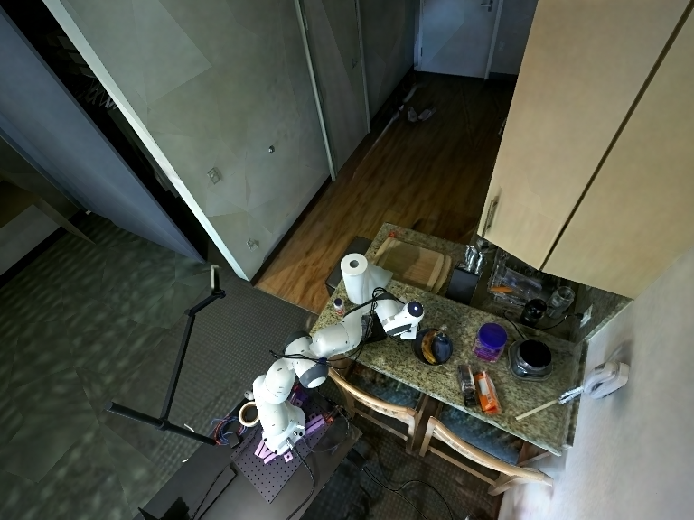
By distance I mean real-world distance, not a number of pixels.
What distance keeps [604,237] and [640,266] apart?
0.516 feet

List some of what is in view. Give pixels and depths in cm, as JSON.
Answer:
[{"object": "white plastic fixture", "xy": [600, 390], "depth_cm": 114.6}, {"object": "cabinet door", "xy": [595, 69], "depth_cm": 78.9}, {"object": "chair", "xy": [380, 396], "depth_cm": 190.1}]

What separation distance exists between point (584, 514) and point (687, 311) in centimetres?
66.6

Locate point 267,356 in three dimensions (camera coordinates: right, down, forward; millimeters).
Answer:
(-642, 781, 2796)

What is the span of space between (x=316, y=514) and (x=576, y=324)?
1877mm

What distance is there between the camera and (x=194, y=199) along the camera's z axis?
7.565ft

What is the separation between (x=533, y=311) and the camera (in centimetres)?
161.4

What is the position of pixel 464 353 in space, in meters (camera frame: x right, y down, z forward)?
(0.560, 0.444, 1.636)

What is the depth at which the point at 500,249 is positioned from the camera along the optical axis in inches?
79.59

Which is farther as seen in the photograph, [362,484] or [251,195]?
[251,195]

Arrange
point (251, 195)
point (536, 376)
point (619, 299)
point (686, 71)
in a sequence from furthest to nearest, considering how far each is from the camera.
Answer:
point (251, 195)
point (536, 376)
point (619, 299)
point (686, 71)

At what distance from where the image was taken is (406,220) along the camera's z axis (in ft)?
11.301

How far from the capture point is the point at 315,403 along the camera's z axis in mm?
1801

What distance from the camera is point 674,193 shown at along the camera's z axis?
0.876m

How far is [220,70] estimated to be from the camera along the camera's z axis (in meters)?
2.184

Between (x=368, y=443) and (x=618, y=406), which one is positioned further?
(x=368, y=443)

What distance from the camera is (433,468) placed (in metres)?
2.196

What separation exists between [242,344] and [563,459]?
231.6 centimetres
